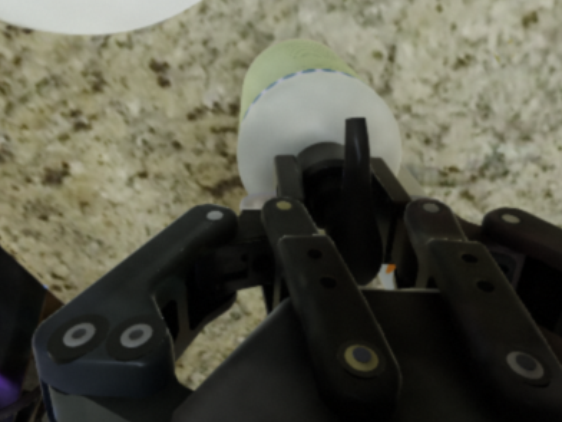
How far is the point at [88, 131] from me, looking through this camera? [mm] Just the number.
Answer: 323
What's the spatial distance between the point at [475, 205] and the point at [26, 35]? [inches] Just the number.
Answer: 14
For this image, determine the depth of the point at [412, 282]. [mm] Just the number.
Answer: 134
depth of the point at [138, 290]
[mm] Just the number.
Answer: 88
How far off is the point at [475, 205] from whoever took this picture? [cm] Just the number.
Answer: 37
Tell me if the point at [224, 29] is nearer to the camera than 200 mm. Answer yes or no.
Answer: No.
